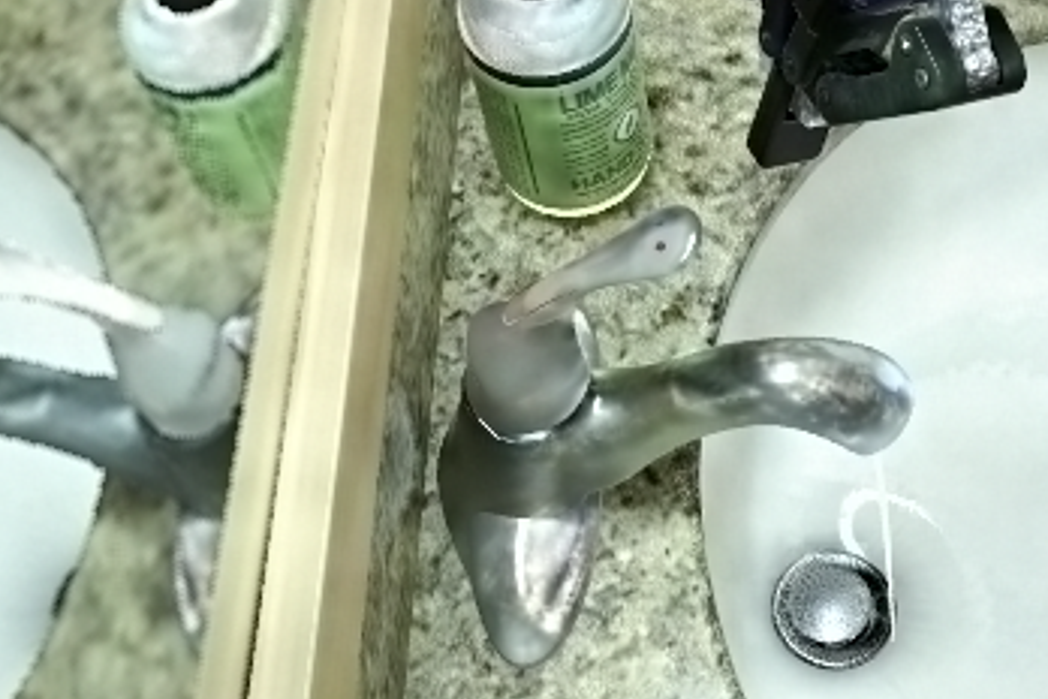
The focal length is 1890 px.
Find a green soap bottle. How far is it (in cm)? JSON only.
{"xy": [549, 149], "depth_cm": 75.4}
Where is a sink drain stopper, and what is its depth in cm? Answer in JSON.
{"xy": [829, 613], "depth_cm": 84.5}
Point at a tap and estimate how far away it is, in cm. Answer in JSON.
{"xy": [540, 486], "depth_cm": 69.8}
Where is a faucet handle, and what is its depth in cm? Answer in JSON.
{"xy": [507, 338], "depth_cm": 65.5}
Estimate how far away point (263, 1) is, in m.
0.596
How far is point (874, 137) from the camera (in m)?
0.871
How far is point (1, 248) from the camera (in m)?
0.400
